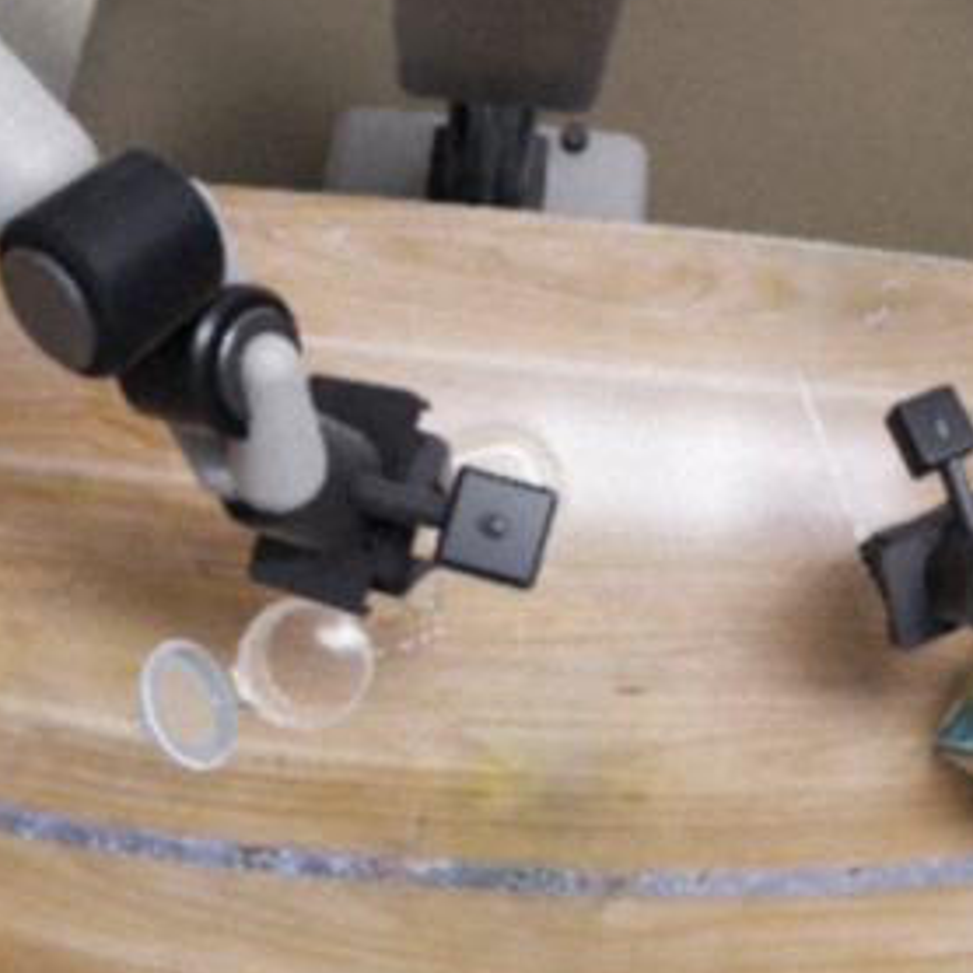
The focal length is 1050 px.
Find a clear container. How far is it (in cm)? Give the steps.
Pixel: (295, 687)
Edge pixels: (260, 612), (303, 731)
Span in the image = sqrt((303 - 260)^2 + (731 - 612)^2) = 127 px
Real span ≈ 7.6 cm
Depth = focal length * real span / span in the image = 1050 * 7.6 / 127 = 62.8 cm
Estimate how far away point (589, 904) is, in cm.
63.5
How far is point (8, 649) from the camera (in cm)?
67.0
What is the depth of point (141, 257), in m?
0.322
